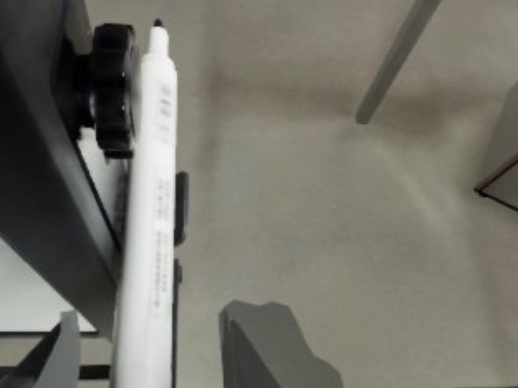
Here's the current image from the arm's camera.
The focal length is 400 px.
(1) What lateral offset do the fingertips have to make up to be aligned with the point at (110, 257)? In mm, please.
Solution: 12 mm left.
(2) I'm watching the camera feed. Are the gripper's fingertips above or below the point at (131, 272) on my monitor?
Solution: In the image, the gripper's fingertips are below the point at (131, 272).
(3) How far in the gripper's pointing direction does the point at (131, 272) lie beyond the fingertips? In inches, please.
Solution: The point at (131, 272): 0.4 in.
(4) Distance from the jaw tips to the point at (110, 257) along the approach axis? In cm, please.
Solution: Around 1.7 cm to go.
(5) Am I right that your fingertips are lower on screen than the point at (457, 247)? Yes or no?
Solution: Yes.
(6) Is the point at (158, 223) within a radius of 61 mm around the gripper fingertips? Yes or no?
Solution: yes
